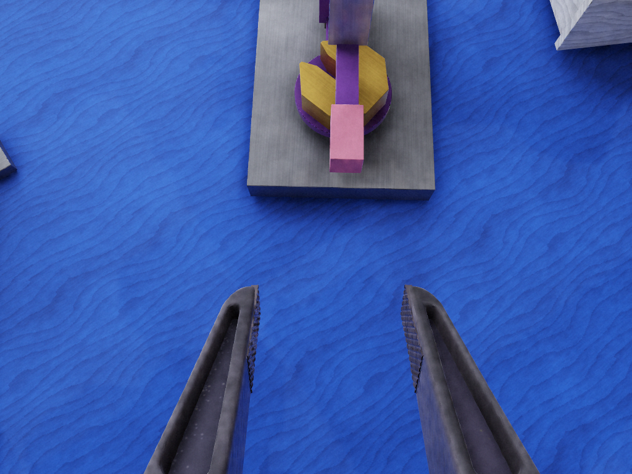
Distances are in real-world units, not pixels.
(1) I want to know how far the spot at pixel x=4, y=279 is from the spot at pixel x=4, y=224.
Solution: Straight line: 0.031 m.
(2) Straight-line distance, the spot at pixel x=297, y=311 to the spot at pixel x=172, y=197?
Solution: Roughly 0.096 m.
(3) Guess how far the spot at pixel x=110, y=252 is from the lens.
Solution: That's 0.273 m.
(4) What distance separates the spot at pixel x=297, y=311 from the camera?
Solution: It's 0.264 m away.
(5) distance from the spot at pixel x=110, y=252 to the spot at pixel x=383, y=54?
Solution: The distance is about 0.190 m.
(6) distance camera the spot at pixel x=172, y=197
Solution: Its depth is about 0.282 m.
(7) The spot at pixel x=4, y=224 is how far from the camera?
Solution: Estimated at 0.278 m.
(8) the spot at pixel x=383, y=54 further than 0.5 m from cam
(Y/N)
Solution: N
